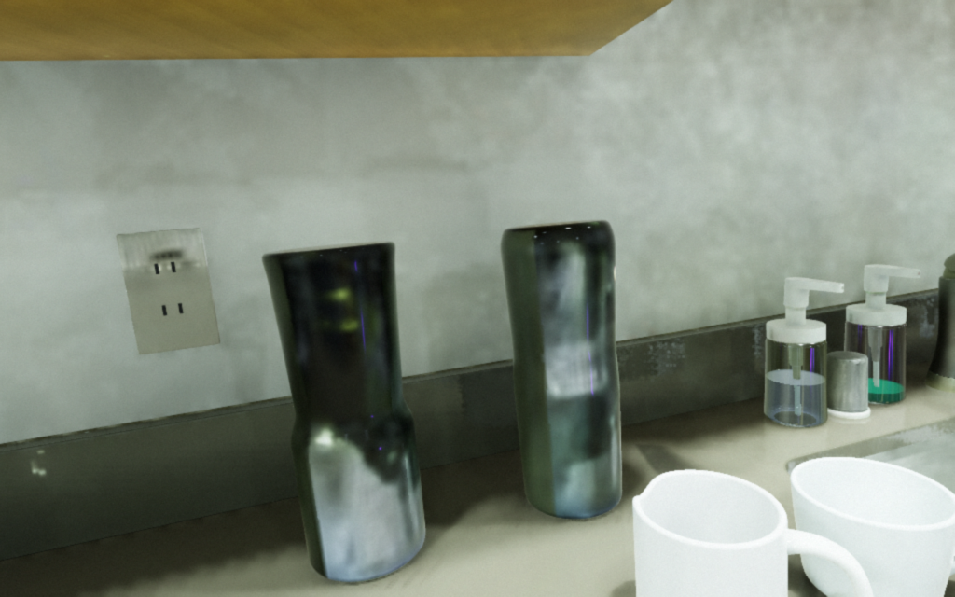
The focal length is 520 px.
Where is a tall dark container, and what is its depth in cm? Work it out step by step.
Position in the image: (359, 402)
Opposite edges: (327, 245), (365, 581)
Size in pixels = sqrt((365 - 327)^2 + (581 - 245)^2) = 338 px
Real size ≈ 25.3 cm
Depth = focal length * real size / size in pixels = 520 * 25.3 / 338 = 38.9 cm
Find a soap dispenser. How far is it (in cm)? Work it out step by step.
Position in the image: (800, 385)
Opposite edges: (795, 427), (797, 343)
Size in pixels = sqrt((797 - 795)^2 + (427 - 343)^2) = 84 px
Real size ≈ 9.6 cm
Depth = focal length * real size / size in pixels = 520 * 9.6 / 84 = 59.4 cm
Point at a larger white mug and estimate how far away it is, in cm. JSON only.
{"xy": [698, 558], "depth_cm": 26.6}
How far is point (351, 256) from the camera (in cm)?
36.4
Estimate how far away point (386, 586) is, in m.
0.393
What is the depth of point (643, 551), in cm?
29.4
